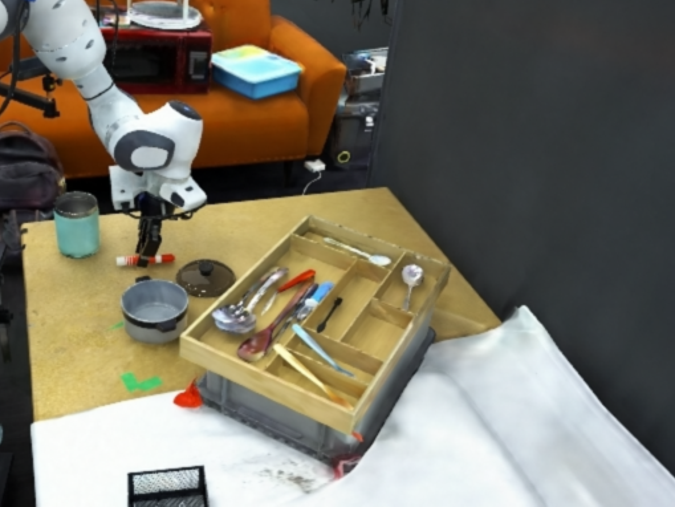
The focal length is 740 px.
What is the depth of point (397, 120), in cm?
189.1
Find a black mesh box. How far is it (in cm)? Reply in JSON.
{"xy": [133, 502], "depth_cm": 107.7}
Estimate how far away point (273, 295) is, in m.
1.308
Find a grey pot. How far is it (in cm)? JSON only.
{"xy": [158, 312], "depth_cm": 143.1}
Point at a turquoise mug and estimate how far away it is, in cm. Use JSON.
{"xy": [78, 218], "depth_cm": 150.3}
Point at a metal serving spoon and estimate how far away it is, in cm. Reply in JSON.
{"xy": [236, 315], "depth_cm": 124.1}
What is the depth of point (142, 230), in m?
1.500
